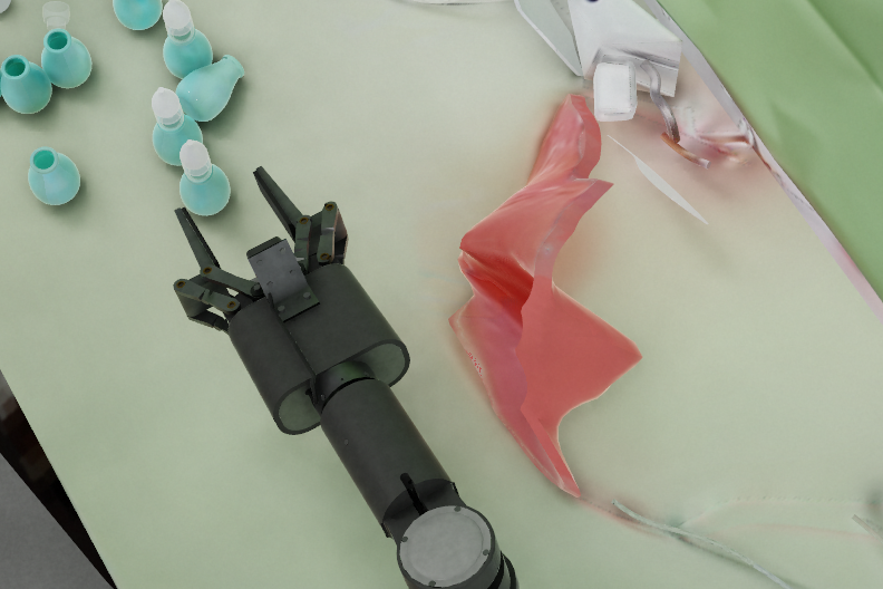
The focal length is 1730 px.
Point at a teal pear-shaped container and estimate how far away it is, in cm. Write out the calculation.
Position in the image: (212, 191)
Edges: (181, 198), (229, 182)
Apparent span = √((229 − 181)² + (198 − 182)²) = 51 px
Physical span ≈ 3.7 cm
Depth = focal length × physical span ÷ apparent span = 1730 × 3.7 ÷ 51 = 125.5 cm
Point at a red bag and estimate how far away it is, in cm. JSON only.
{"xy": [572, 351], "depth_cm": 116.0}
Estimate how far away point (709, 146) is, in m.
1.302
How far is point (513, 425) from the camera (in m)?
1.222
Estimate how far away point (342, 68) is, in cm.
132.6
